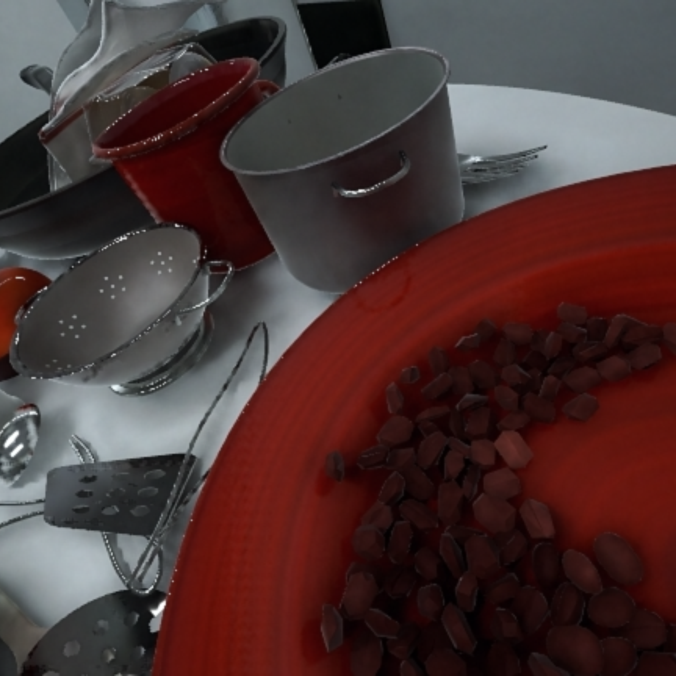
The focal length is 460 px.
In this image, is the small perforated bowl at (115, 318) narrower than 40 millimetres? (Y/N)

N

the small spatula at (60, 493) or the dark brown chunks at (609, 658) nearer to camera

the dark brown chunks

